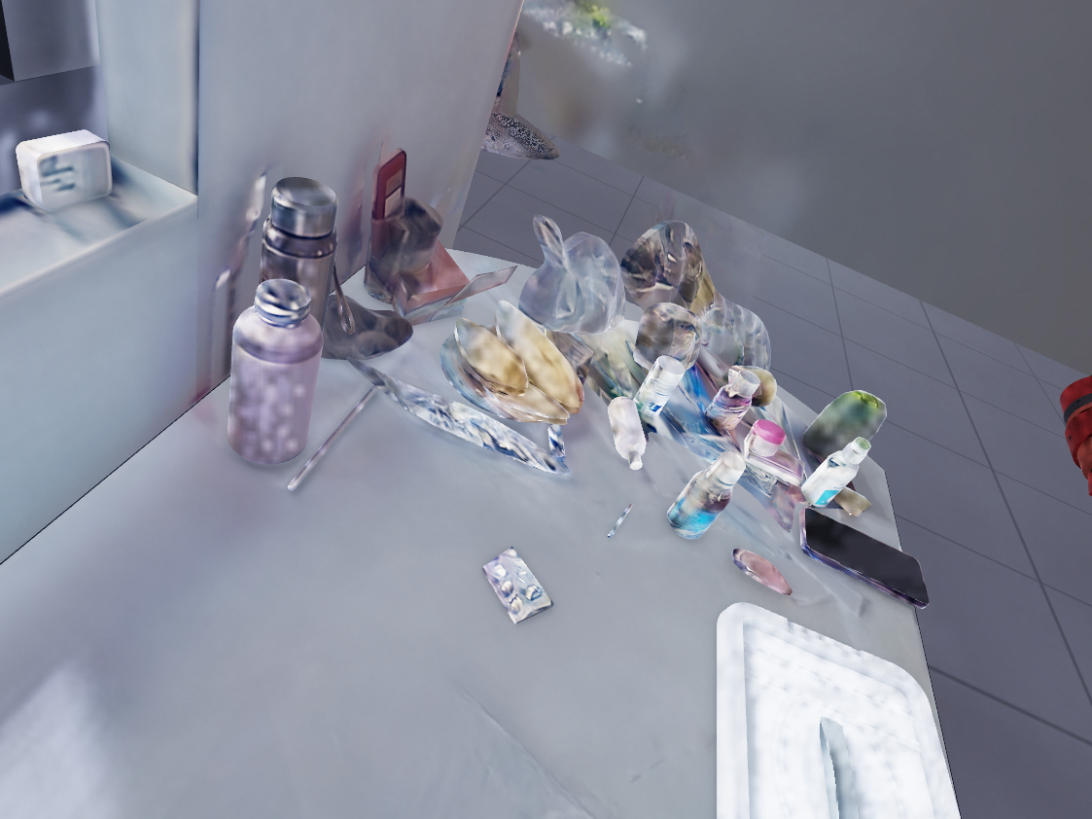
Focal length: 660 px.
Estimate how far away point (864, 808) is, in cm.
58.0
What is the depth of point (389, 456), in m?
0.711
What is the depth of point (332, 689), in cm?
51.6
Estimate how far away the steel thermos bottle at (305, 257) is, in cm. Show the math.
Physical span ≈ 7.2 cm
Edges: (260, 263), (336, 253)
Apparent span = √((336 − 260)² + (263 − 253)²) = 77 px
Depth = focal length × physical span / apparent span = 660 × 7.2 / 77 = 61.7 cm
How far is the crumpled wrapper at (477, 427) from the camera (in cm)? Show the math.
Physical span ≈ 24.7 cm
Edges: (370, 382), (566, 466)
Apparent span = √((566 − 370)² + (466 − 382)²) = 213 px
Depth = focal length × physical span / apparent span = 660 × 24.7 / 213 = 76.5 cm
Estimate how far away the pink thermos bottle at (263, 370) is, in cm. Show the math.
Physical span ≈ 7.4 cm
Edges: (231, 369), (317, 374)
Apparent span = √((317 − 231)² + (374 − 369)²) = 86 px
Depth = focal length × physical span / apparent span = 660 × 7.4 / 86 = 56.8 cm
